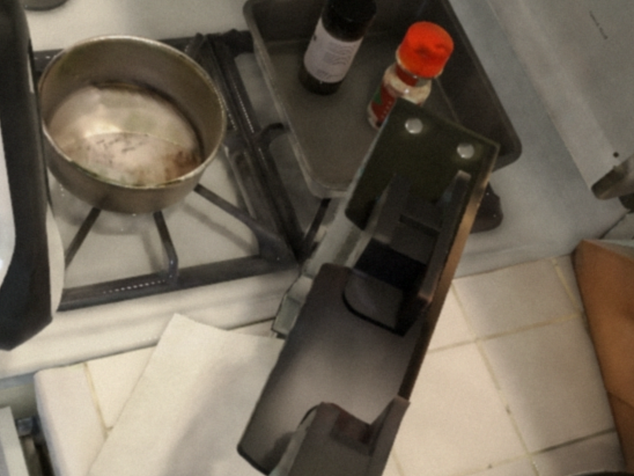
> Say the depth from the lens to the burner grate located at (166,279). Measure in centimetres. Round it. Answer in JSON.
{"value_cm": 95}
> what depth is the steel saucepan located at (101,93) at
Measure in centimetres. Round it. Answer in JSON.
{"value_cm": 101}
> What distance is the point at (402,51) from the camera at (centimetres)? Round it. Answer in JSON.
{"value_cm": 100}
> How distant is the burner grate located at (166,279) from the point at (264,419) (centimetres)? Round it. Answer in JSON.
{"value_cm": 35}
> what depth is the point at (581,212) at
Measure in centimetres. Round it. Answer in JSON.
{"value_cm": 110}
